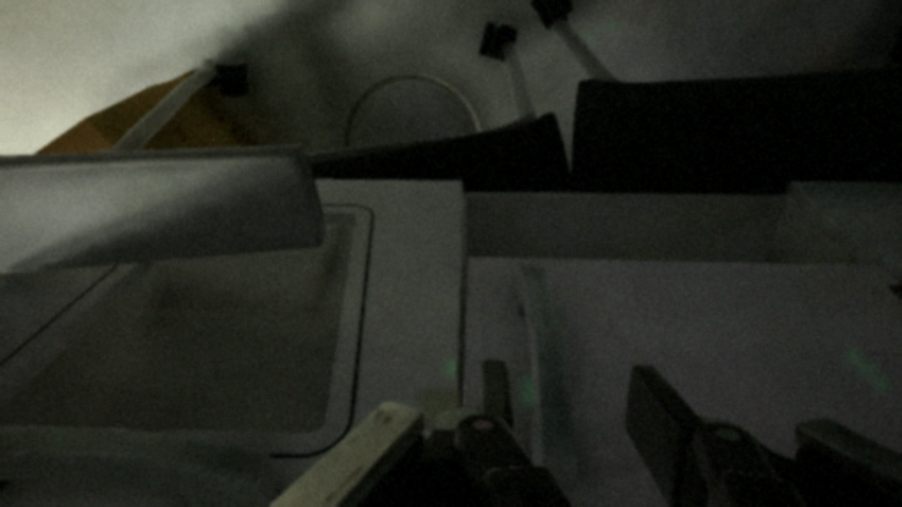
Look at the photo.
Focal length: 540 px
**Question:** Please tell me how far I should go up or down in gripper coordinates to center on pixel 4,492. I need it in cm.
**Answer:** Down: 5 cm

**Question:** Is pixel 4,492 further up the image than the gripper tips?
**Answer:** No

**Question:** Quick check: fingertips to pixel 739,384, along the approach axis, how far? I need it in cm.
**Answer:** 7 cm

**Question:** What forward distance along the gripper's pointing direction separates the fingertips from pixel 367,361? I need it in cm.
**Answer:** 8 cm

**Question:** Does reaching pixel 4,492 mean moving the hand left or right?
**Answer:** Left

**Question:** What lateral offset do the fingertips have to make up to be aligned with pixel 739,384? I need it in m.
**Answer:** Right: 0.09 m

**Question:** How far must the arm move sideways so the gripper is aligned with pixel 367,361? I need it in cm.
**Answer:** Left: 7 cm

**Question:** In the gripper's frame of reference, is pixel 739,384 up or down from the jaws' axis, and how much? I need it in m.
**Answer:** Down: 0.03 m

